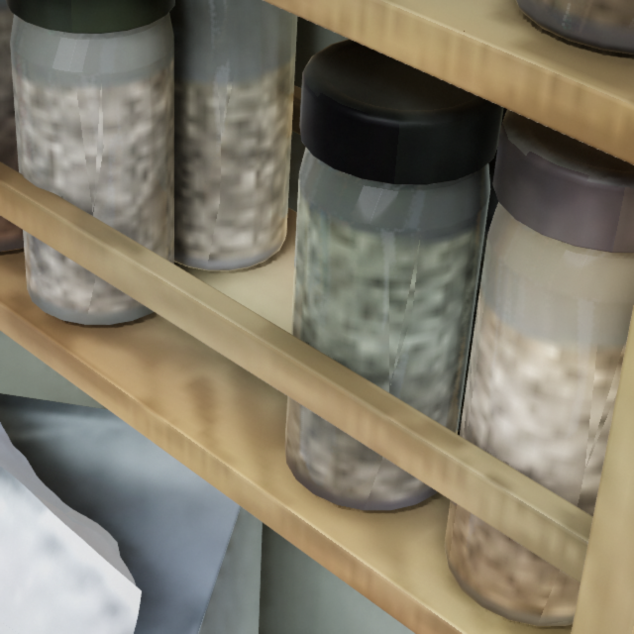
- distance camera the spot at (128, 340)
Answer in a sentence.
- The spot at (128, 340) appears at a camera distance of 0.385 meters.
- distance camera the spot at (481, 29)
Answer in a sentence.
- The spot at (481, 29) appears at a camera distance of 0.244 meters.
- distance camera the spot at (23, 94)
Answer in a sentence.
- The spot at (23, 94) appears at a camera distance of 0.358 meters.
